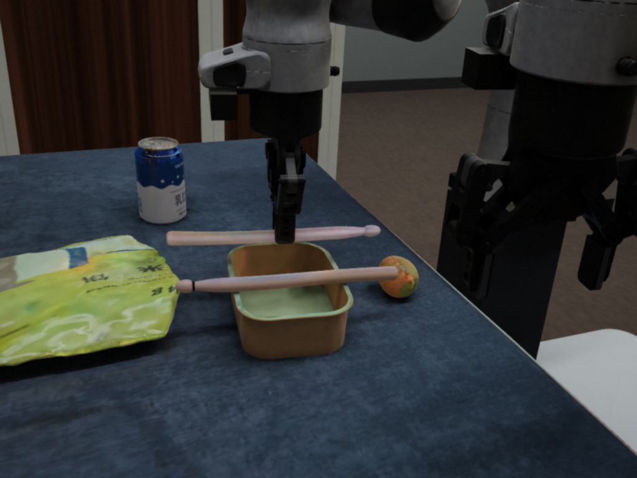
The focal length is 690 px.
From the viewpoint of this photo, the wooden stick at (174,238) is 74.6 centimetres away.
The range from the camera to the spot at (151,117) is 170.0 centimetres.
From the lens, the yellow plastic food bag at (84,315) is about 68.4 centimetres away.
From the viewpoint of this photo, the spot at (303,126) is 68.6 centimetres away.
